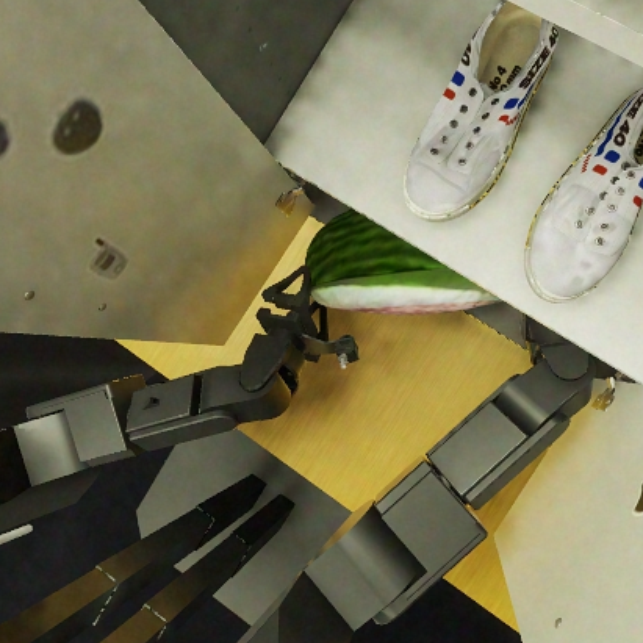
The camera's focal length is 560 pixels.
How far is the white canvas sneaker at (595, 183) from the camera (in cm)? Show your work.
Real size ≈ 8.2 cm
Edges: (568, 169), (641, 207)
Apparent size = √((641 - 568)² + (207 - 169)²) = 82 px
Distance = focal length · real size / apparent size = 560 · 8.2 / 82 = 56.0 cm
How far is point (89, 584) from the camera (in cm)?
80.0
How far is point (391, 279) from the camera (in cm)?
68.3
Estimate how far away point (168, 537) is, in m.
1.02
